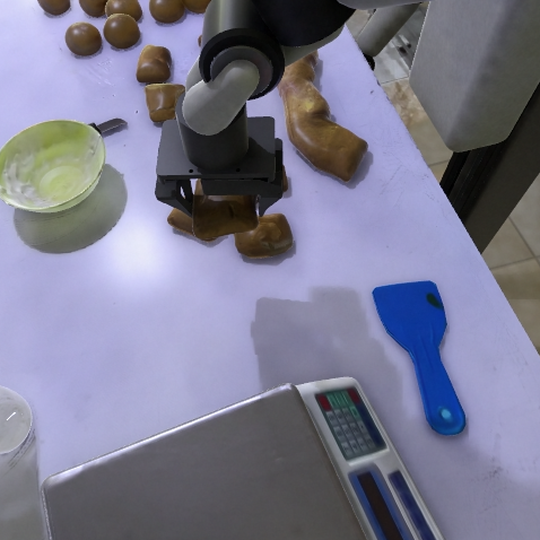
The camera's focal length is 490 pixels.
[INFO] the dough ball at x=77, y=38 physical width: 63 mm
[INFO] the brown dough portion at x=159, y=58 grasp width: 53 mm
